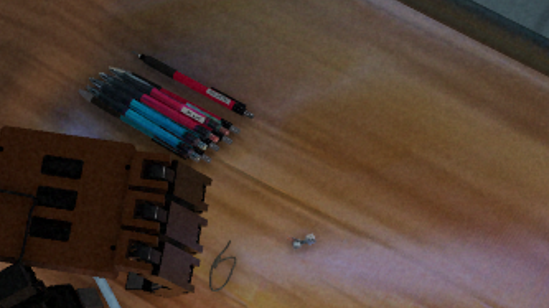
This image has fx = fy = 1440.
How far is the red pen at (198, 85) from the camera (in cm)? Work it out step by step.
True size ~ 14.6 cm
Edges: (133, 51), (253, 115)
Size in the image = sqrt((253 - 133)**2 + (115 - 51)**2) = 136 px
Distance = focal length * true size / size in the image = 1440 * 14.6 / 136 = 154.6 cm
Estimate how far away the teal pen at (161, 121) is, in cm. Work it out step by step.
True size ~ 12.5 cm
Edges: (102, 86), (205, 148)
Size in the image = sqrt((205 - 102)**2 + (148 - 86)**2) = 120 px
Distance = focal length * true size / size in the image = 1440 * 12.5 / 120 = 150.0 cm
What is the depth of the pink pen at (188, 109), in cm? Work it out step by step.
True size ~ 12.5 cm
Edges: (122, 74), (229, 131)
Size in the image = sqrt((229 - 122)**2 + (131 - 74)**2) = 121 px
Distance = focal length * true size / size in the image = 1440 * 12.5 / 121 = 148.8 cm
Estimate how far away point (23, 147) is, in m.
1.278
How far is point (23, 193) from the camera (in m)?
1.260
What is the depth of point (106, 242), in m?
1.246
